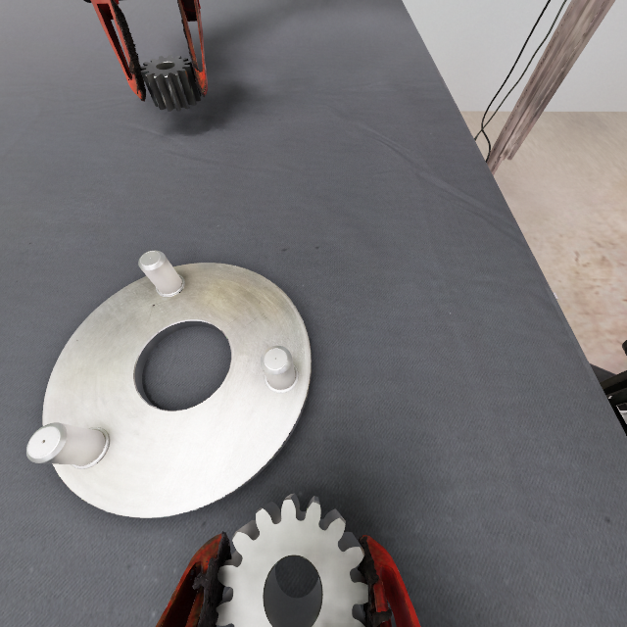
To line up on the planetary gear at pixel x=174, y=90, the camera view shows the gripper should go up.
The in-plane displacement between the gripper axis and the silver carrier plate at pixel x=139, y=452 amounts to 7 centimeters left and 0 centimeters up.
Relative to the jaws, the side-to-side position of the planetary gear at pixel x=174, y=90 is 11 centimeters left.
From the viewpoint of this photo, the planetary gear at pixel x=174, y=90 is 24 centimeters away.
